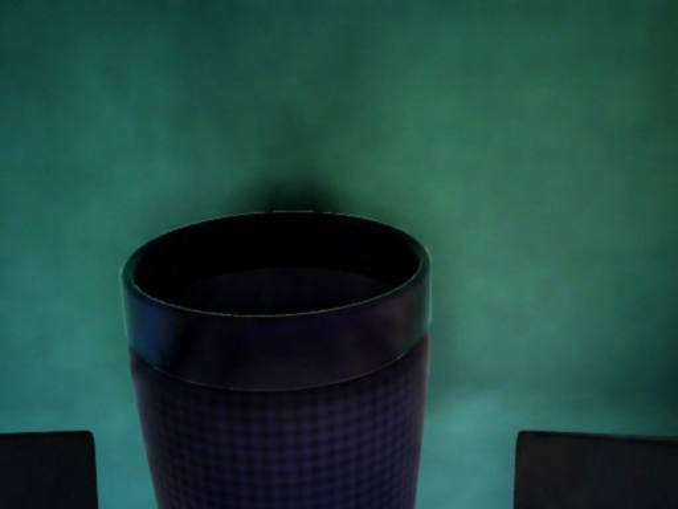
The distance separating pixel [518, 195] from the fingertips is 4.8 centimetres.
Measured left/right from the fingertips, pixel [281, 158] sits 0.3 centimetres to the left.
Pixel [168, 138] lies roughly 4.9 centimetres from the fingertips.
